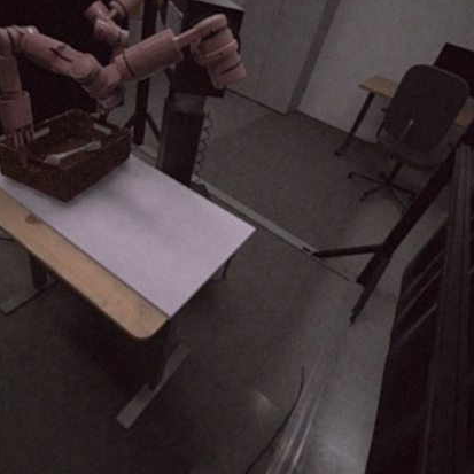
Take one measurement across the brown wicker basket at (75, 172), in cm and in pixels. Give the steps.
Actual size ≈ 43.8 cm
Edges: (11, 180), (131, 132)
Apparent size = √((131 − 11)² + (180 − 132)²) = 129 px
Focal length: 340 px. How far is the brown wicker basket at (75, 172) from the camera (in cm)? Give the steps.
Distance from the camera = focal length × actual size / apparent size = 340 × 43.8 / 129 = 115.4 cm
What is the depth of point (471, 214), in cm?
174.0
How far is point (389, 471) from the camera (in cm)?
113.5
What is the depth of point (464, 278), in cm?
71.9
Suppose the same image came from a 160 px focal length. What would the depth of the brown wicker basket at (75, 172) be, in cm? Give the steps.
Distance from the camera = focal length × actual size / apparent size = 160 × 43.8 / 129 = 54.3 cm
